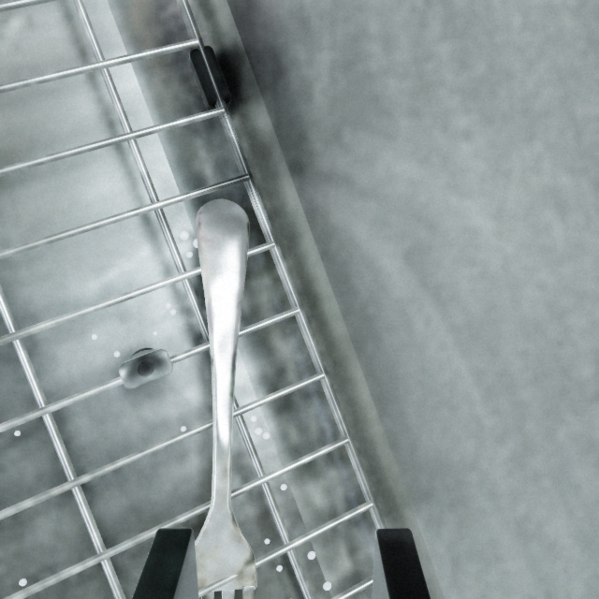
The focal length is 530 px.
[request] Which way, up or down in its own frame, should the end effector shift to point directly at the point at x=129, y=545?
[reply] Down.
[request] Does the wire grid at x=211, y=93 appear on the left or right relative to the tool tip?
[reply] Left.
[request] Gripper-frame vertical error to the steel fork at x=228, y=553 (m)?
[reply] 0.058 metres down.
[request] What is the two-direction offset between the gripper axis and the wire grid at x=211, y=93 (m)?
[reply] 0.030 metres left, then 0.098 metres up.
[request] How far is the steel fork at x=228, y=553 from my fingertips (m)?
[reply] 0.087 metres.
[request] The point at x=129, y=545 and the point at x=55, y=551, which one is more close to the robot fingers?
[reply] The point at x=129, y=545.
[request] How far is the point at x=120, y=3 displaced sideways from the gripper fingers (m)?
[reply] 0.070 metres left.
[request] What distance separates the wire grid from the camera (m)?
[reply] 0.202 metres.
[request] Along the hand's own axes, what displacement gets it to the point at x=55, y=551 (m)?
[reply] 0.092 metres left, then 0.071 metres down, then 0.076 metres forward.
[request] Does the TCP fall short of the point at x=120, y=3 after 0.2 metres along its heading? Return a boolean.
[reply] False
